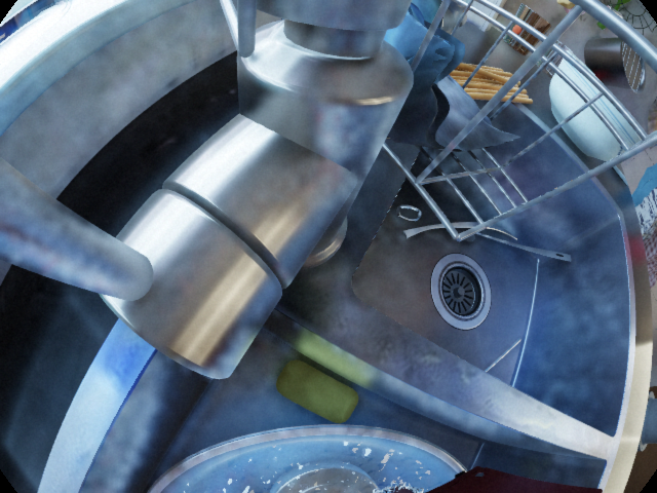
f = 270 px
Question: The wire caddy at (596, 171) or the green sponge at (340, 405), which one's closer? Answer in a sentence.
Answer: Between the green sponge at (340, 405) and the wire caddy at (596, 171), the one closer to the camera is the wire caddy.

Question: Which is at less depth: the point at (476, 151) or the silver tap lever at (58, 230)? Answer in a sentence.
Answer: Of the point at (476, 151) and the silver tap lever at (58, 230), the shallower in depth is the silver tap lever at (58, 230).

Question: Looking at this photo, is the metal utensil at (545, 252) farther from the camera than the point at (625, 280)?
Answer: Yes

Question: Does the point at (199, 178) appear deeper in the image than the point at (492, 443)?
Answer: No

